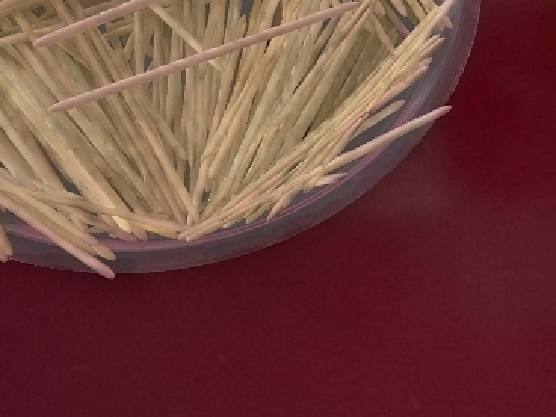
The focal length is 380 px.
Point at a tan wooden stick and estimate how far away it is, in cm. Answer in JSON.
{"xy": [319, 17], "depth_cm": 8.0}
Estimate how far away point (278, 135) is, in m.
0.09
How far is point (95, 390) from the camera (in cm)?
8.4
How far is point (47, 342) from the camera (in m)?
0.09
